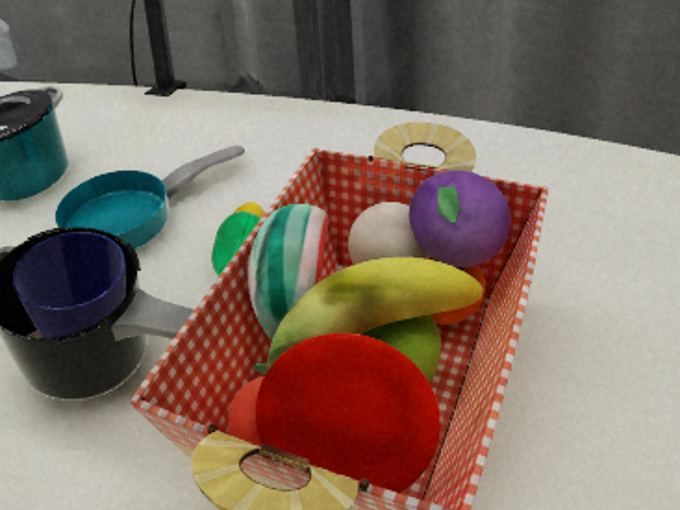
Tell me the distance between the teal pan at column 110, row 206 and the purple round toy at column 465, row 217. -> 37.8 cm
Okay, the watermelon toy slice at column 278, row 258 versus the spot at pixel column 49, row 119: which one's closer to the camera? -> the watermelon toy slice at column 278, row 258
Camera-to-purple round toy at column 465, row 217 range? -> 39.2 cm
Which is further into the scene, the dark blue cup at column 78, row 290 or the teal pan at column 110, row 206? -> the teal pan
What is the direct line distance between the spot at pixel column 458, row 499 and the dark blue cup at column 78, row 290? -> 31.1 cm
